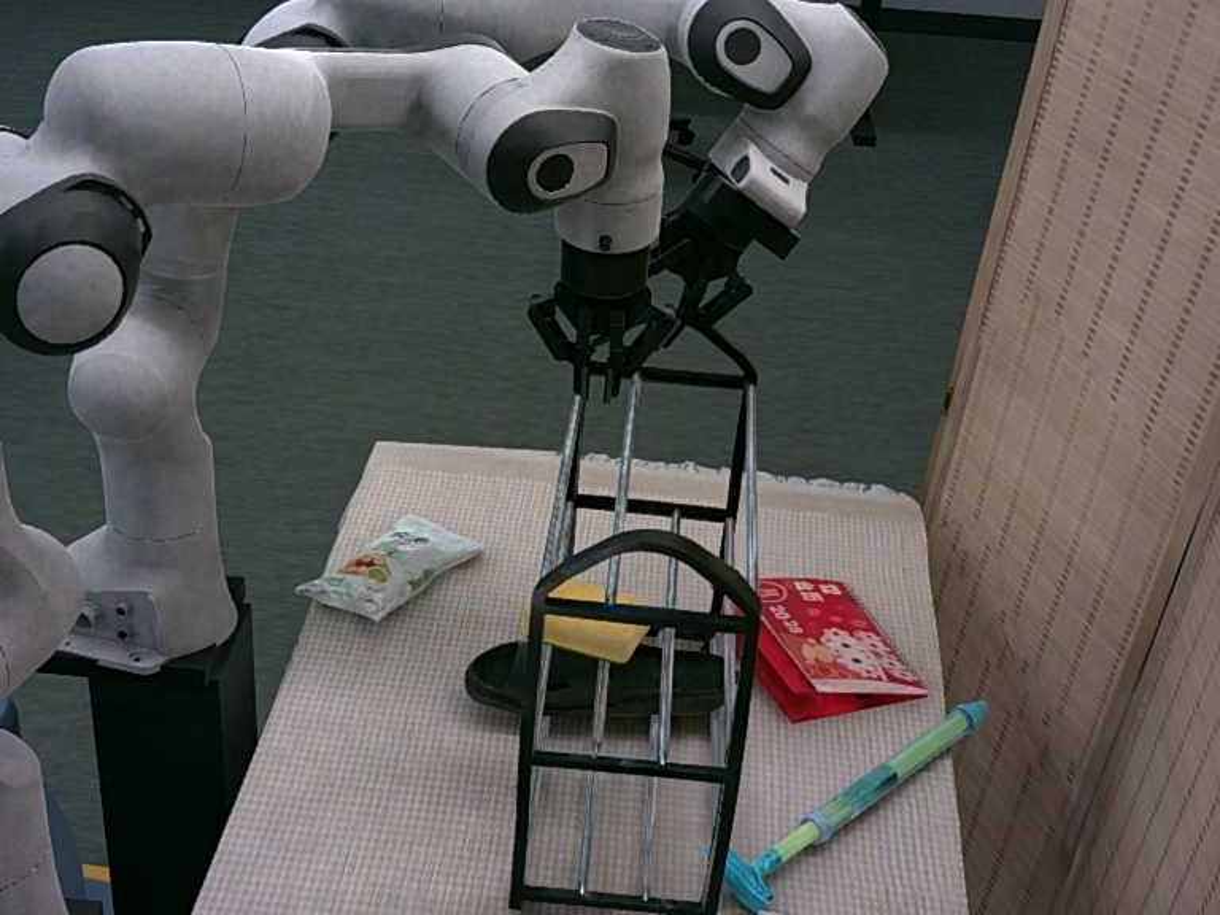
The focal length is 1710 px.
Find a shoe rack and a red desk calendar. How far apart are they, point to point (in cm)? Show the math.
Shoe rack: at (723, 579), depth ~ 134.5 cm
Red desk calendar: at (810, 658), depth ~ 182.7 cm
Gap across the image ~ 17.3 cm
Depth gap = 182.7 - 134.5 = 48.2 cm
Straight-line distance = sqrt(gap across the image**2 + depth gap**2) = sqrt(17.3**2 + 48.2**2) = 51.2 cm
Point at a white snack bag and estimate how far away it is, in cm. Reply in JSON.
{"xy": [396, 569], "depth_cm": 192.2}
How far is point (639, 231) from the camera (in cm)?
139.6
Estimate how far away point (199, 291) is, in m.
1.66
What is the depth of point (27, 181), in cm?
107.2
